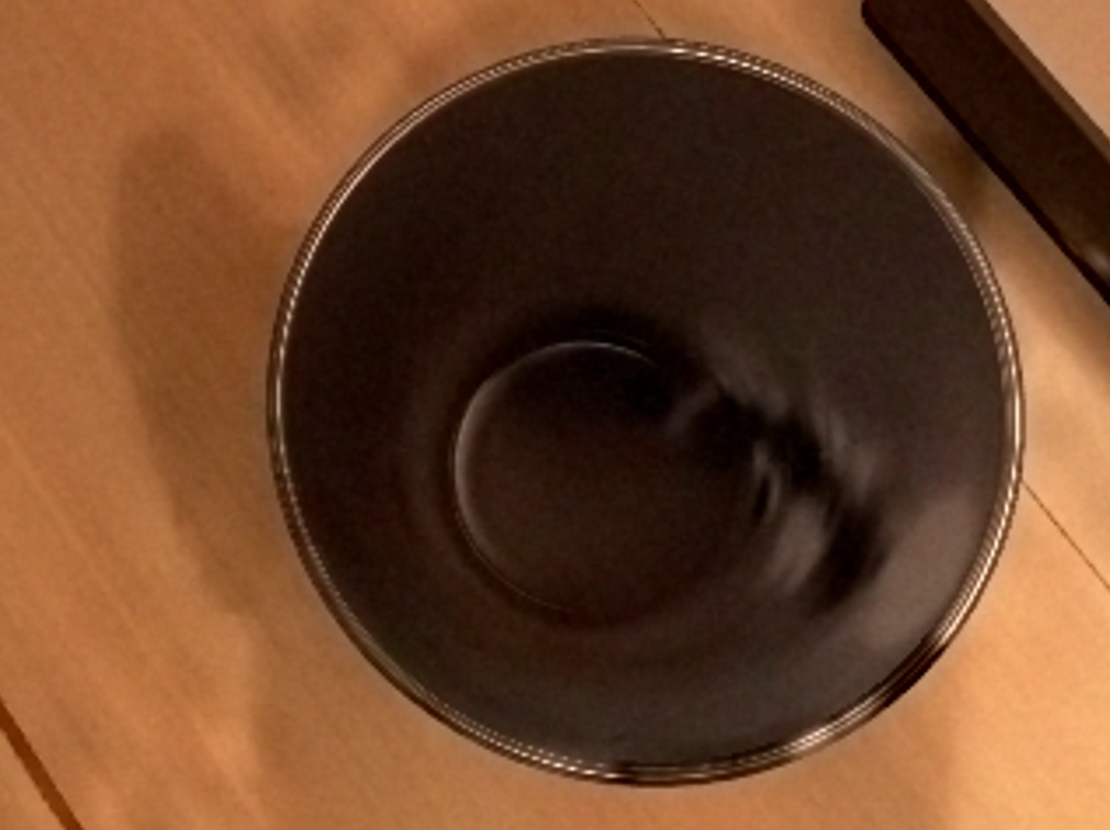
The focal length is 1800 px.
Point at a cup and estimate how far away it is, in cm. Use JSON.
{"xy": [519, 341], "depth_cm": 27.8}
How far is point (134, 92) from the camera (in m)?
0.30
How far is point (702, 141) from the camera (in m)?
0.20
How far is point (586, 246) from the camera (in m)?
0.24
